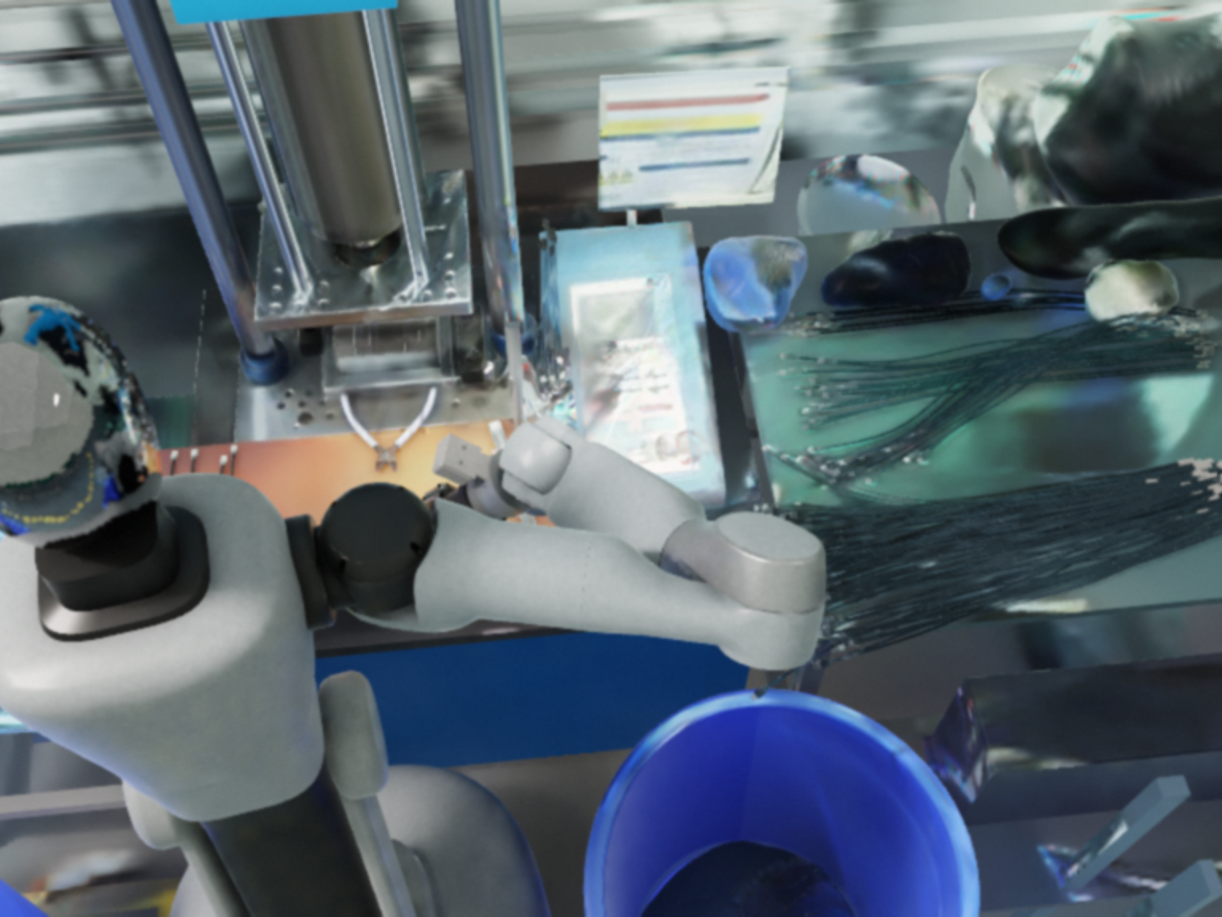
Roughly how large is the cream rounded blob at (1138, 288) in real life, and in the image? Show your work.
Actual size ~ 14.7 cm
Edges: (1085, 295), (1177, 284)
Size in pixels = sqrt((1177 - 1085)**2 + (295 - 284)**2) = 93 px
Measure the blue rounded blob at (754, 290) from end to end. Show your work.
Actual size ~ 14.5 cm
Edges: (754, 235), (754, 330)
Size in pixels = 330 - 235 = 95 px
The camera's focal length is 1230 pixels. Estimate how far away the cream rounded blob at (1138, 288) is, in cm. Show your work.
Depth = focal length * actual size / size in pixels = 1230 * 14.7 / 93 = 194.4 cm
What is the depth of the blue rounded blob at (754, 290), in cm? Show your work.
Depth = focal length * actual size / size in pixels = 1230 * 14.5 / 95 = 187.7 cm
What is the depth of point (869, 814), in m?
1.86
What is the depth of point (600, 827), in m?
1.67
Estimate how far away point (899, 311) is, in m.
1.91
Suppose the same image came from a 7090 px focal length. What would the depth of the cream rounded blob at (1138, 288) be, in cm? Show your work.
Depth = focal length * actual size / size in pixels = 7090 * 14.7 / 93 = 1120.7 cm
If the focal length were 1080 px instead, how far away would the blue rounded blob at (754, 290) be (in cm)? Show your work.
Depth = focal length * actual size / size in pixels = 1080 * 14.5 / 95 = 164.8 cm
